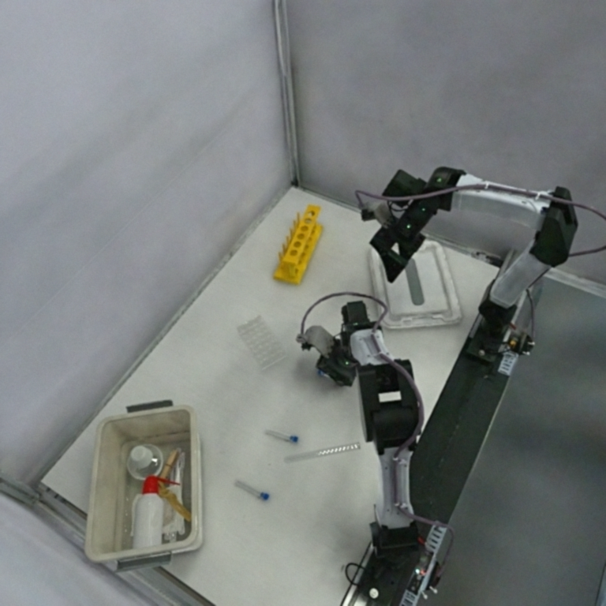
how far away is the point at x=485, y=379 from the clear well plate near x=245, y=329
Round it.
about 0.6 m
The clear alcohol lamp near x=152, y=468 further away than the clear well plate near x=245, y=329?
no
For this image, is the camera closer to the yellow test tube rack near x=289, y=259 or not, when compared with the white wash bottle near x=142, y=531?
no
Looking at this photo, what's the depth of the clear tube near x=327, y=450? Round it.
about 1.2 m
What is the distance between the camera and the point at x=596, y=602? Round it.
about 1.0 m
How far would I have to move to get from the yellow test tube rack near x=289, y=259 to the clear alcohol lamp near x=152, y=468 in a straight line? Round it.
about 0.6 m
